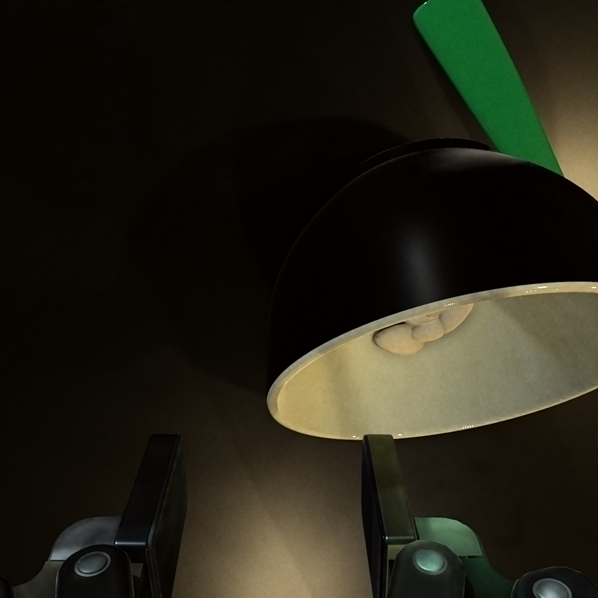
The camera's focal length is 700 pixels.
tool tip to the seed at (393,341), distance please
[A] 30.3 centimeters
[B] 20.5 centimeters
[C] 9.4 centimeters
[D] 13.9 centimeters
[C] 9.4 centimeters
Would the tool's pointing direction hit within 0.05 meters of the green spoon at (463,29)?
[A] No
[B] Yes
[A] No
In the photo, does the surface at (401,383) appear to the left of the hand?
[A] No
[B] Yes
[A] No
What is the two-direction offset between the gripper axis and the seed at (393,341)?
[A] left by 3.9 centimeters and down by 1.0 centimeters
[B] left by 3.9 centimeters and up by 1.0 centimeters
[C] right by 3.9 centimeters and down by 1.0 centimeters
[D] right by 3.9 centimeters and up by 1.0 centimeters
[C] right by 3.9 centimeters and down by 1.0 centimeters
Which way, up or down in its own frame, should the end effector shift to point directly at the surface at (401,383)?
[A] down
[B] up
[A] down
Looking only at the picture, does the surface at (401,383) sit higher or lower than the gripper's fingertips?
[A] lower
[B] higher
[B] higher
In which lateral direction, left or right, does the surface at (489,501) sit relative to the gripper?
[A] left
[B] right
[B] right
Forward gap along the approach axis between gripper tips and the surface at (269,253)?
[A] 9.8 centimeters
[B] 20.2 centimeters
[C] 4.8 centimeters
[A] 9.8 centimeters
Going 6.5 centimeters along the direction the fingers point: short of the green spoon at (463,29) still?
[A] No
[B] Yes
[B] Yes
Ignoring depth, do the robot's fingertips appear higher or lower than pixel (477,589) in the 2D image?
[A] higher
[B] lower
[A] higher
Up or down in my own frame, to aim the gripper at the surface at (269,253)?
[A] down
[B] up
[B] up
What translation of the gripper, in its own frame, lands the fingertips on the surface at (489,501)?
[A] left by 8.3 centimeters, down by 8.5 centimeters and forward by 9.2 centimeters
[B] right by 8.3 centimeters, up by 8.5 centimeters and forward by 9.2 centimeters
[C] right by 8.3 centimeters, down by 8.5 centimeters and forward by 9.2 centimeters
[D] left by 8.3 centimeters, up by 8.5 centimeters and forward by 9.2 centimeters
[C] right by 8.3 centimeters, down by 8.5 centimeters and forward by 9.2 centimeters
